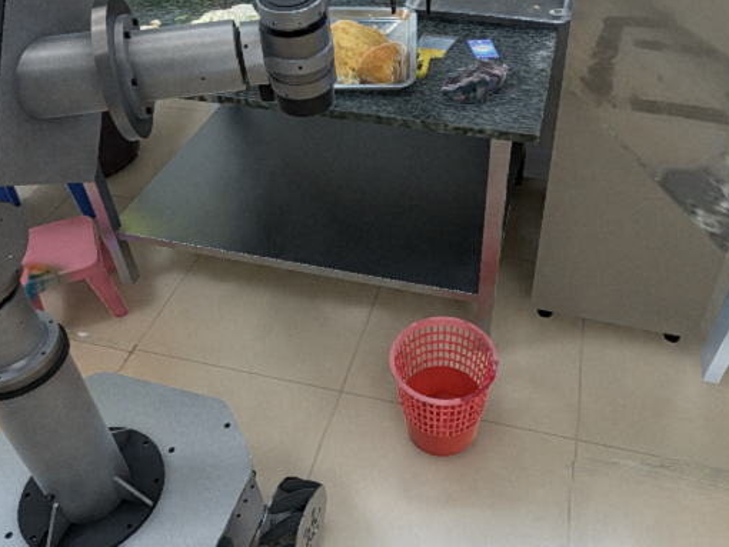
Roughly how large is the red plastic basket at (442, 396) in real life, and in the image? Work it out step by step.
True size ≈ 32.1 cm
Opposite edges: (432, 317), (466, 448)
Apparent size = √((466 - 432)² + (448 - 317)²) = 135 px
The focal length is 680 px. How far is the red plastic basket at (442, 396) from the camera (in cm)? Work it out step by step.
Distance from the camera = focal length · true size / apparent size = 680 · 32.1 / 135 = 161.7 cm
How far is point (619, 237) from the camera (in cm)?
162.6
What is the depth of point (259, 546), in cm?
131.1
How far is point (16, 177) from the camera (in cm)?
75.2
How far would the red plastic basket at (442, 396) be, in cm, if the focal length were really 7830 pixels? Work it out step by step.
Distance from the camera = focal length · true size / apparent size = 7830 · 32.1 / 135 = 1861.8 cm
